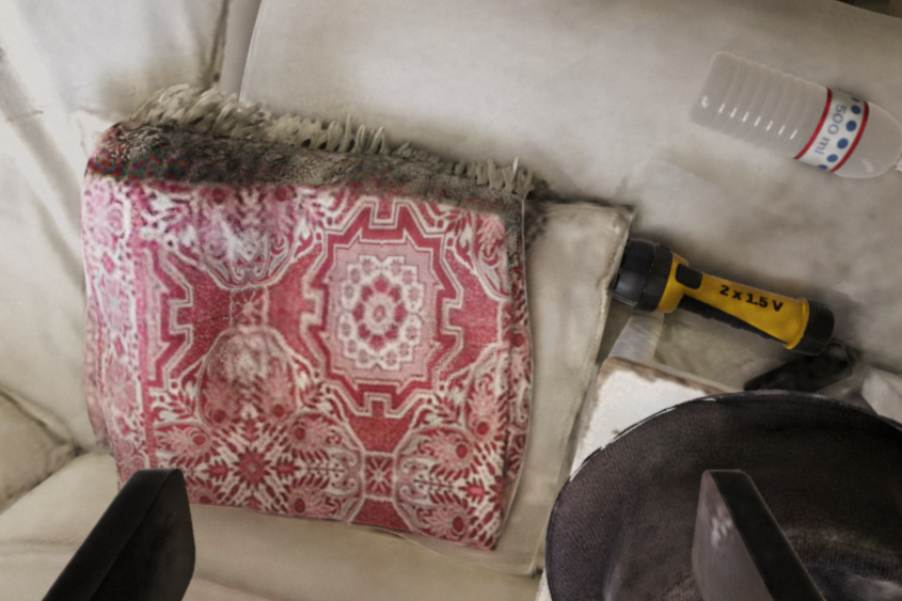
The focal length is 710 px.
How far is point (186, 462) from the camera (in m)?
0.673
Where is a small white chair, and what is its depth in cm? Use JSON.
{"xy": [613, 397], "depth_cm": 47.3}
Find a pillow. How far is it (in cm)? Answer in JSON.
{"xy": [583, 239], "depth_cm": 65.9}
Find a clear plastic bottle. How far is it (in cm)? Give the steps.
Position in the image: (768, 114)
Edge pixels: (788, 156), (814, 83)
Span in the image = √((814 − 788)² + (156 − 83)²) = 77 px
Physical span ≈ 6.4 cm
Depth = focal length × physical span ÷ span in the image = 710 × 6.4 ÷ 77 = 59.0 cm
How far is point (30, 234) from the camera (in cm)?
79.3
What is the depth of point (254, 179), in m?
0.615
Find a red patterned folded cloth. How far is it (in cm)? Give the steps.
Position in the image: (411, 296)
Edge pixels: (88, 278), (532, 345)
Span in the image = √((532 − 88)² + (345 − 278)²) = 449 px
Physical span ≈ 39.2 cm
Depth = focal length × physical span ÷ span in the image = 710 × 39.2 ÷ 449 = 62.0 cm
